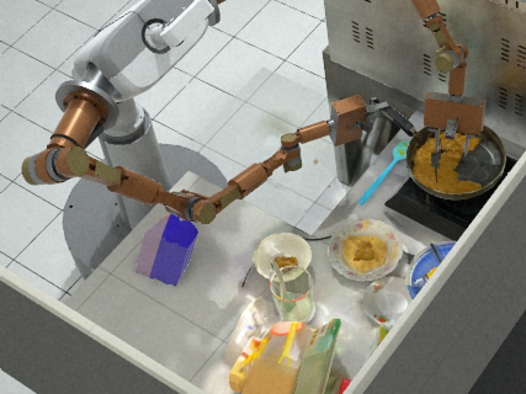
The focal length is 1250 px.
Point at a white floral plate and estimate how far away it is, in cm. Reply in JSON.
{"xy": [333, 253], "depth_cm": 339.1}
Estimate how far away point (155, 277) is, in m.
3.42
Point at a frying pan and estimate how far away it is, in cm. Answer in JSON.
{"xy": [492, 150], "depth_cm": 341.4}
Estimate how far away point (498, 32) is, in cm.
325.2
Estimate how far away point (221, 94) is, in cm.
471.9
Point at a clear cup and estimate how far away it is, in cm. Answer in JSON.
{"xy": [297, 278], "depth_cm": 329.2}
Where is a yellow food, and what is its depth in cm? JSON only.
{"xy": [351, 245], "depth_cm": 341.4}
